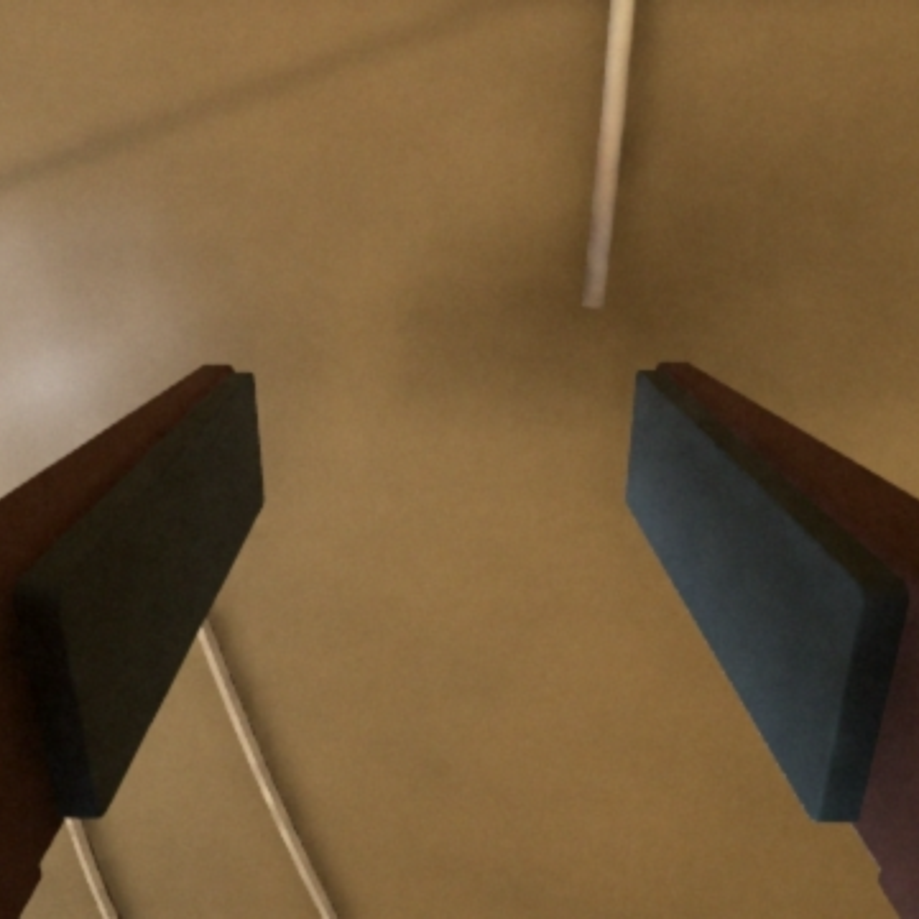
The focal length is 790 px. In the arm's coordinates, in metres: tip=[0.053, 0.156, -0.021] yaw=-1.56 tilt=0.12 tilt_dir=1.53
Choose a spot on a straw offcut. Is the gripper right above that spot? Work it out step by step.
Straw offcut: pixel (616, 116)
Spot straight below the gripper: (460, 387)
Gap right in the picture ≈ 0.022 m
Gap up in the picture ≈ 0.043 m
Picture right, in the arm's axes = (cos(yaw), sin(yaw)) = (cos(-1.56), sin(-1.56)) = (0.011, -1.000)
Picture up, in the arm's axes = (-sin(yaw), cos(yaw)) = (1.000, 0.011)
Move = gap right × picture right + gap up × picture up = 0.022 × (0.011, -1.000) + 0.043 × (1.000, 0.011) = (0.043, -0.022) m
New position = tip + move = (0.053, 0.156) + (0.043, -0.022) = (0.096, 0.134) m
Length of the move = √(0.043² + (-0.022)²) = 0.048 m
Lined up (within 0.02 m)? 0.048 ≥ 0.02, so no
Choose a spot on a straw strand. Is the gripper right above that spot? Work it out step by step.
Straw strand: pixel (85, 848)
Spot straight below the gripper: (460, 387)
Gap right in the picture ≈ -0.086 m
Gap up in the picture ≈ -0.110 m
Picture right, in the arm's axes = (cos(yaw), sin(yaw)) = (cos(-1.56), sin(-1.56)) = (0.011, -1.000)
Picture up, in the arm's axes = (-sin(yaw), cos(yaw)) = (1.000, 0.011)
Move = gap right × picture right + gap up × picture up = -0.086 × (0.011, -1.000) + (-0.110) × (1.000, 0.011) = (-0.111, 0.085) m
New position = tip + move = (0.053, 0.156) + (-0.111, 0.085) = (-0.058, 0.241) m
Length of the move = √((-0.111)² + 0.085²) = 0.140 m
Lined up (within 0.02 m)? 0.140 ≥ 0.02, so no
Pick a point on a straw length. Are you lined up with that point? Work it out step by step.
Straw length: pixel (310, 874)
Spot straight below the gripper: (460, 387)
Gap right in the picture ≈ -0.032 m
Gap up in the picture ≈ -0.110 m
Picture right, in the arm's axes = (cos(yaw), sin(yaw)) = (cos(-1.56), sin(-1.56)) = (0.011, -1.000)
Picture up, in the arm's axes = (-sin(yaw), cos(yaw)) = (1.000, 0.011)
Move = gap right × picture right + gap up × picture up = -0.032 × (0.011, -1.000) + (-0.110) × (1.000, 0.011) = (-0.110, 0.031) m
New position = tip + move = (0.053, 0.156) + (-0.110, 0.031) = (-0.057, 0.187) m
Length of the move = √((-0.110)² + 0.031²) = 0.114 m
Lined up (within 0.02 m)? 0.114 ≥ 0.02, so no
